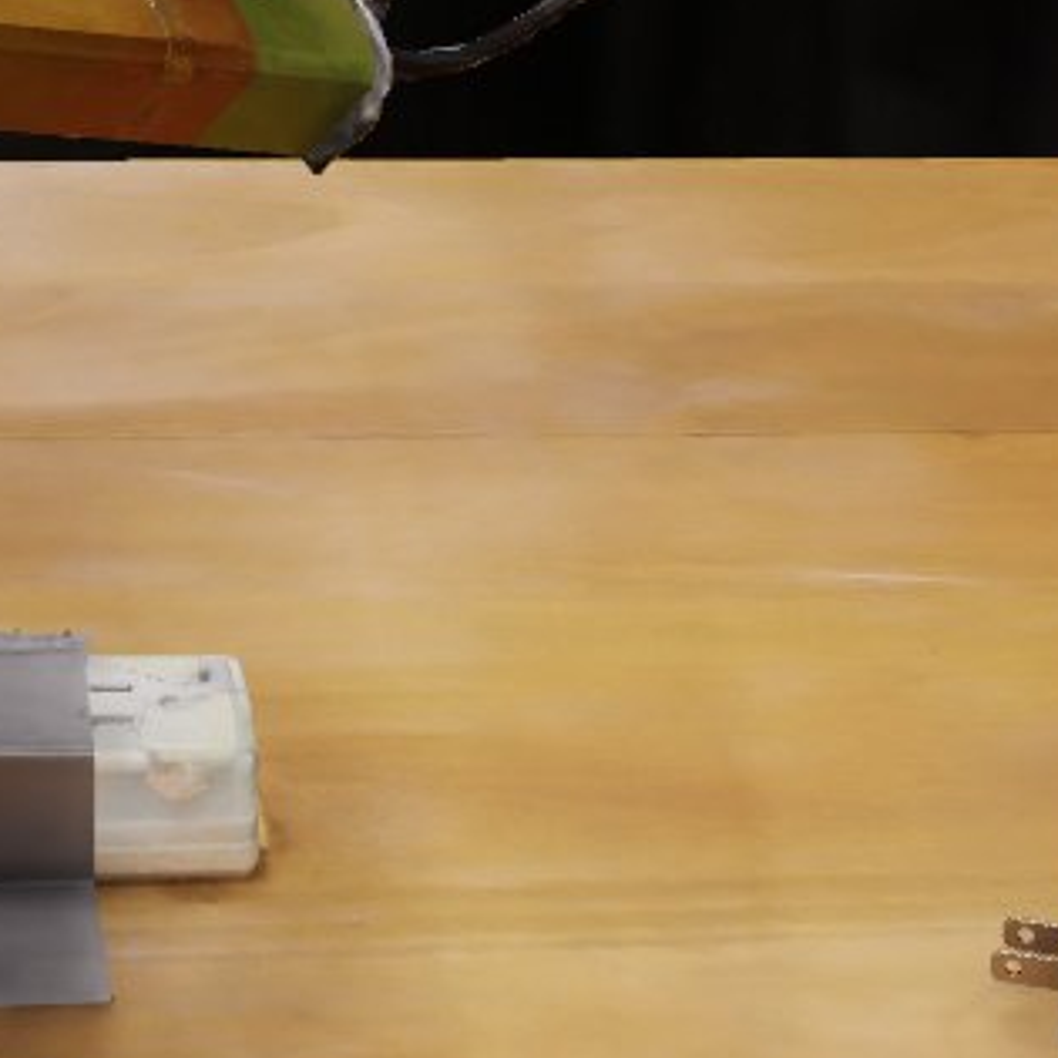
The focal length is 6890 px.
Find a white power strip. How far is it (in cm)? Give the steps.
Pixel: (196, 807)
Endpoints: (94, 769), (258, 761)
Span in the image = sqrt((258 - 94)^2 + (769 - 761)^2) = 164 px
Actual span ≈ 3.1 cm
Distance = focal length * actual span / span in the image = 6890 * 3.1 / 164 = 130.2 cm
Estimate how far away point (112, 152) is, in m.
1.618
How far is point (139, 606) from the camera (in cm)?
139.9
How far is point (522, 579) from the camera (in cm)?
141.6
